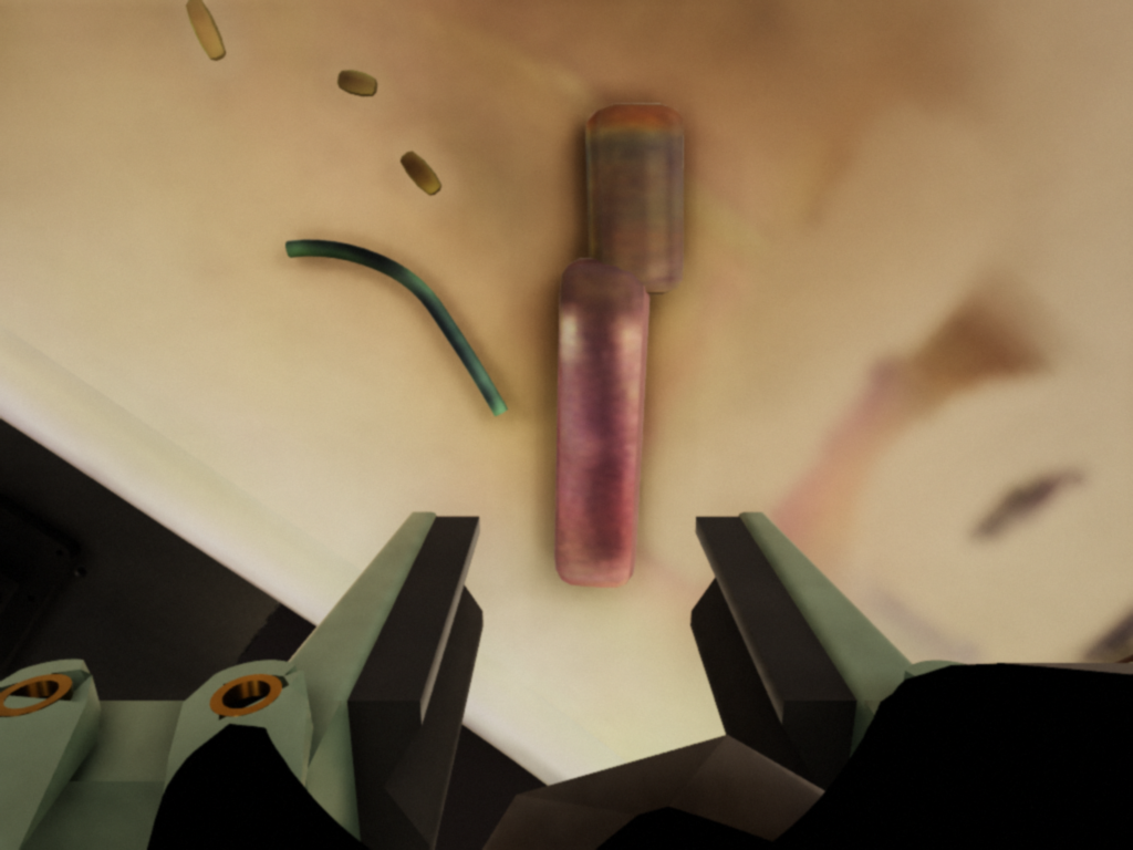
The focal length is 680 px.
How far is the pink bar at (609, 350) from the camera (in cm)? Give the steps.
Physical size ≈ 9.9 cm
Edge pixels: (572, 585), (650, 102)
Apparent size = √((650 - 572)² + (585 - 102)²) = 489 px
Depth = focal length × physical size / apparent size = 680 × 9.9 / 489 = 13.8 cm
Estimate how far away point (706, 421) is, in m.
0.151
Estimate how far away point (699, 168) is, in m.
0.138
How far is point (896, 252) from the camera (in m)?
0.142
